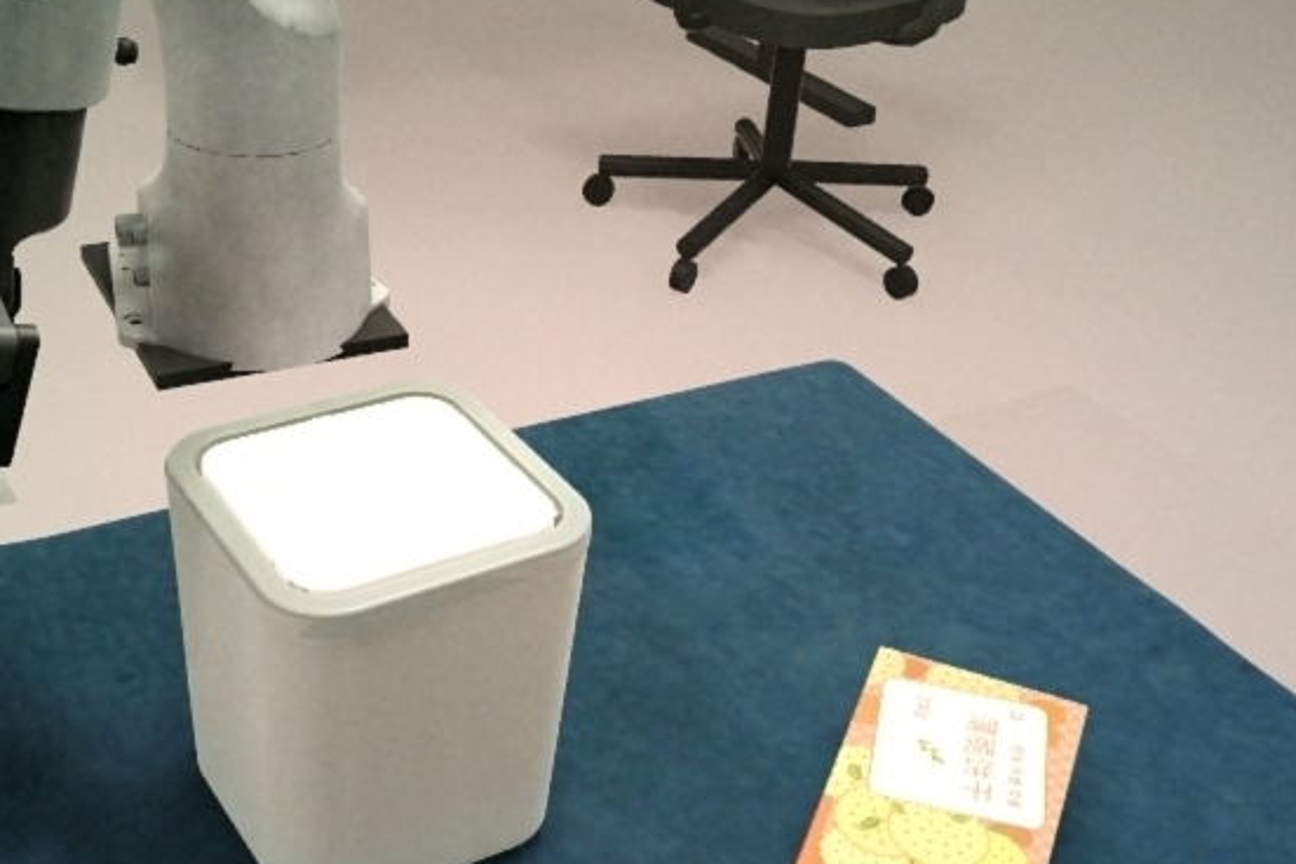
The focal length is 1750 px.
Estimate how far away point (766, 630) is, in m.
0.917
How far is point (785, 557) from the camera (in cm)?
97.5
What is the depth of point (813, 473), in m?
1.054
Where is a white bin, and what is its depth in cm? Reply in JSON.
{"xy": [304, 524], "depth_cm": 68.2}
